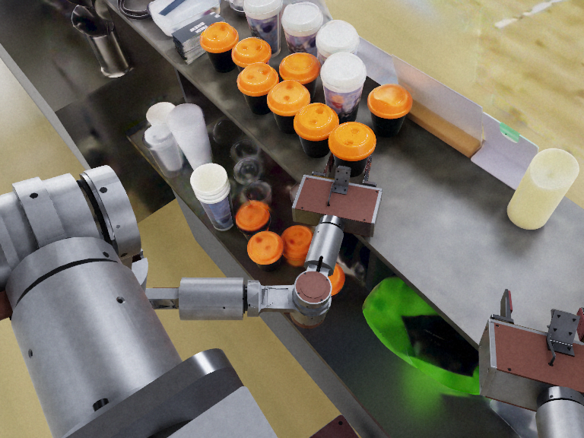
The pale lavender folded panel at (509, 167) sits 99.4 centimetres from the camera.
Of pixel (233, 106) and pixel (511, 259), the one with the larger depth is pixel (233, 106).
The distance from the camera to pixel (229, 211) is 129.6 centimetres.
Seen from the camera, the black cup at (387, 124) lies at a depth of 101.5 centimetres.
